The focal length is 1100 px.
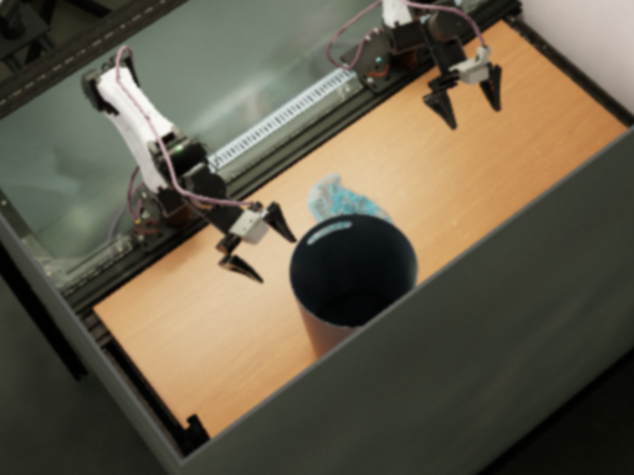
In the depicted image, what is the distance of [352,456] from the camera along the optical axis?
144.4 cm

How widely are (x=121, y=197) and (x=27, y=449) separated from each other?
2.991ft

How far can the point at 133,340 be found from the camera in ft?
7.192

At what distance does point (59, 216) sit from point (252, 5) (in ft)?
2.241

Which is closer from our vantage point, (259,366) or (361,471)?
(361,471)

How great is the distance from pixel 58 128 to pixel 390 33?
0.767 meters

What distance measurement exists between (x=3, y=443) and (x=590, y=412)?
1.538 metres

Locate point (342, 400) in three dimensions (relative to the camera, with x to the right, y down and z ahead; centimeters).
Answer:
(2.9, 18.6, 126.0)

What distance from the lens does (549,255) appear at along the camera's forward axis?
137.1 cm

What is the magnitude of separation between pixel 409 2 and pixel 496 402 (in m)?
0.729

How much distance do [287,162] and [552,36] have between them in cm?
67.4

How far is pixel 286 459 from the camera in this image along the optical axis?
4.200 feet

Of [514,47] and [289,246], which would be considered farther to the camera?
[514,47]

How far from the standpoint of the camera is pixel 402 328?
1217 millimetres

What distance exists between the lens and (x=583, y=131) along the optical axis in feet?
7.716

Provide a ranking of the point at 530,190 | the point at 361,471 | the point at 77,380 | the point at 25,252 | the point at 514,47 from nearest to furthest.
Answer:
1. the point at 25,252
2. the point at 361,471
3. the point at 530,190
4. the point at 514,47
5. the point at 77,380

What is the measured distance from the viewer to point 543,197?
1.209 metres

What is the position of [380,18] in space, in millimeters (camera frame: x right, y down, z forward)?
(144, -502, 2540)

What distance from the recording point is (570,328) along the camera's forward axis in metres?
1.707

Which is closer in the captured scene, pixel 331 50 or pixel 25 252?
pixel 25 252

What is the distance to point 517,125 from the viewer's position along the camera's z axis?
2371 mm

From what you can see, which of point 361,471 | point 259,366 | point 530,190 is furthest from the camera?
point 530,190

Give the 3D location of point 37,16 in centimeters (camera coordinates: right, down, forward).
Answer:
(-66.0, -52.1, 259.7)
